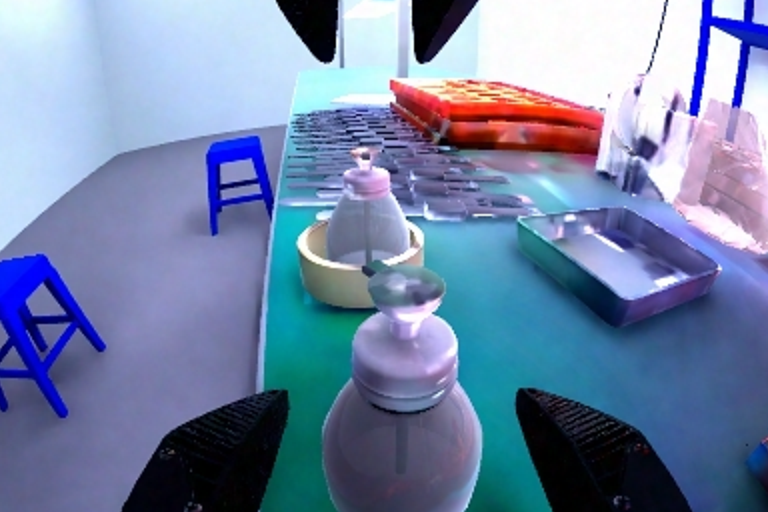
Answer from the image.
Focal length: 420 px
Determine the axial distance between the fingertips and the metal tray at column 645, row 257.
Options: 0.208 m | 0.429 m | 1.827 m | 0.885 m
0.208 m

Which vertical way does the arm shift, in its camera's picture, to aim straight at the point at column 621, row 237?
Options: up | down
up

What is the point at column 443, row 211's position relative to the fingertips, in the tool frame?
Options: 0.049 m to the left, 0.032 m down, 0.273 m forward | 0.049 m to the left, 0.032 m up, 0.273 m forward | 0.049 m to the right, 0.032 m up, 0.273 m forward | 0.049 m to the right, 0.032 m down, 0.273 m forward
0.049 m to the right, 0.032 m up, 0.273 m forward

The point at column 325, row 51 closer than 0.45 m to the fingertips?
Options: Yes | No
Yes

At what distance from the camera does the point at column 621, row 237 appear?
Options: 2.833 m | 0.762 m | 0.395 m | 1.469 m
0.395 m

